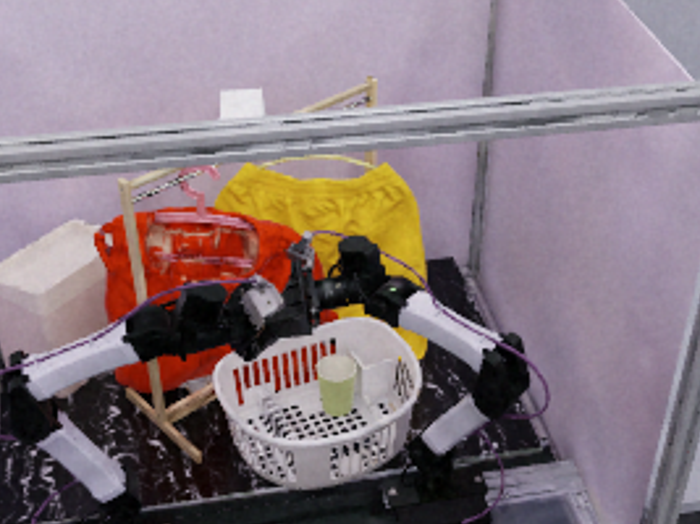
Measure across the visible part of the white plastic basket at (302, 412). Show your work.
True size ≈ 40.4 cm
Edge pixels: (231, 436), (422, 374)
Size in the image = √((422 - 231)² + (436 - 374)²) = 201 px
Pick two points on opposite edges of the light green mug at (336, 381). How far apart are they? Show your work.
True size ≈ 13.2 cm
Edge pixels: (336, 354), (336, 416)
Size in the image = 416 - 354 = 62 px
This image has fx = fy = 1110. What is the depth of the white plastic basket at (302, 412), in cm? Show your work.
Depth = focal length · true size / size in the image = 1110 · 40.4 / 201 = 223.1 cm
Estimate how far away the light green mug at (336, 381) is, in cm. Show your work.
Depth = focal length · true size / size in the image = 1110 · 13.2 / 62 = 236.3 cm
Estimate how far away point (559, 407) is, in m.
2.35
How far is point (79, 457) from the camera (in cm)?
189.9
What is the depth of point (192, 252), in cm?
216.8
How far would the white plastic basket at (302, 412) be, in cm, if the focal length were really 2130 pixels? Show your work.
Depth = focal length · true size / size in the image = 2130 · 40.4 / 201 = 428.1 cm
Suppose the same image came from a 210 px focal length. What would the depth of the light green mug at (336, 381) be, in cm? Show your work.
Depth = focal length · true size / size in the image = 210 · 13.2 / 62 = 44.7 cm
